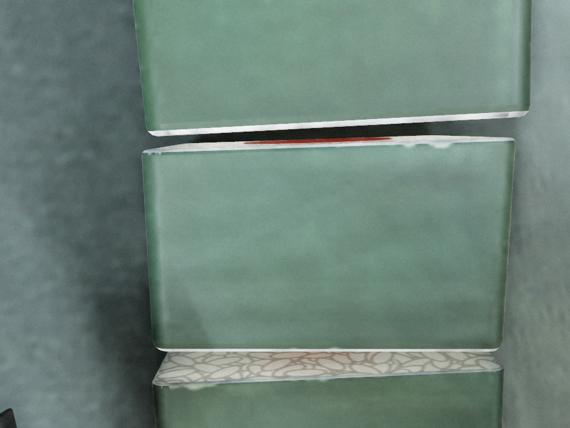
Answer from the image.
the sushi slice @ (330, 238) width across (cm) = 2.1
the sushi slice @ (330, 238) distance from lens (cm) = 6.3
